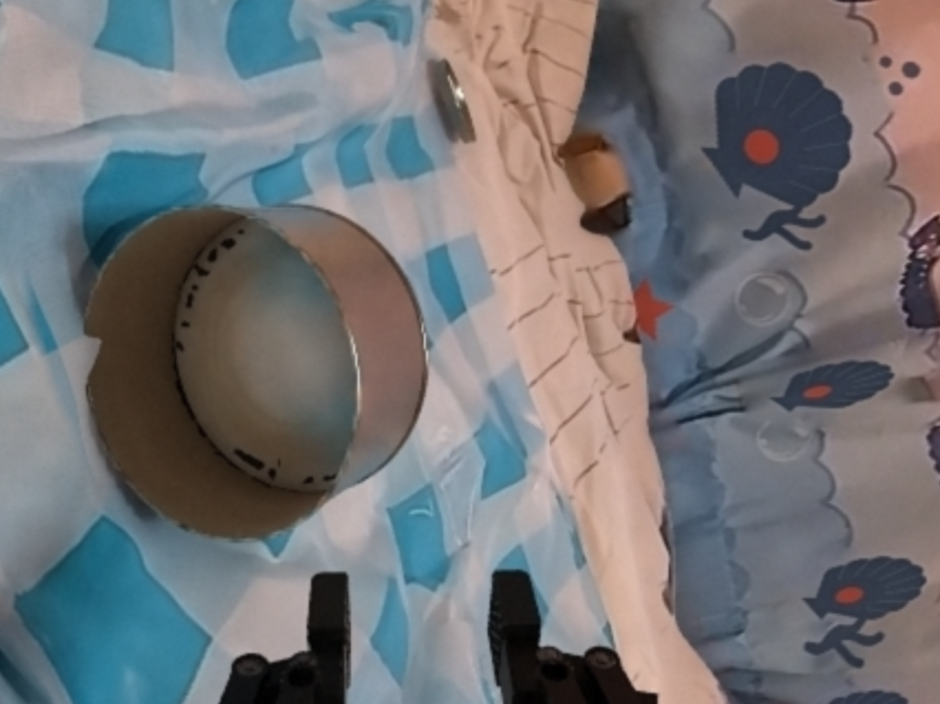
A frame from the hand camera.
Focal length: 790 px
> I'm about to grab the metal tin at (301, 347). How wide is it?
11.1 cm
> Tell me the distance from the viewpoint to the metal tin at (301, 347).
26.2 cm
